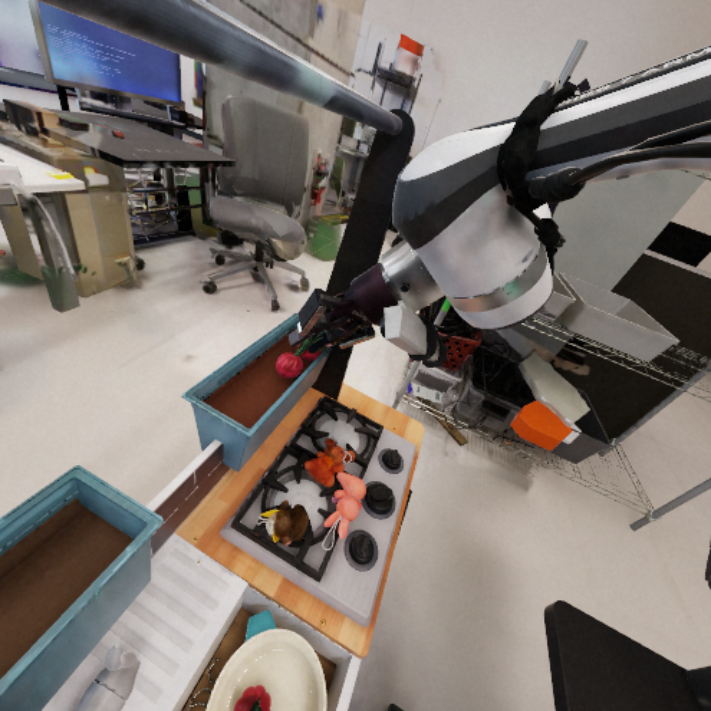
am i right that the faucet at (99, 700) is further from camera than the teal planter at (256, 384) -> No
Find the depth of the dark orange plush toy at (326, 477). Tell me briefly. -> It's roughly 473 mm from the lens.
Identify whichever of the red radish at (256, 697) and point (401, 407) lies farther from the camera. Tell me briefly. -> The more distant is point (401, 407).
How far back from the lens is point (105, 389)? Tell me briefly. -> Depth: 1178 mm.
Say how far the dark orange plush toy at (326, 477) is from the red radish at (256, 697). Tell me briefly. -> Somewhere around 233 mm.
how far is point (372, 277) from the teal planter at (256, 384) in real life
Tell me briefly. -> approx 237 mm
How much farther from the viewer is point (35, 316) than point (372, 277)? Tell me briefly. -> Around 969 mm deeper.
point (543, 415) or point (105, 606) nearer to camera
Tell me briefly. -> Pretty sure it's point (105, 606).
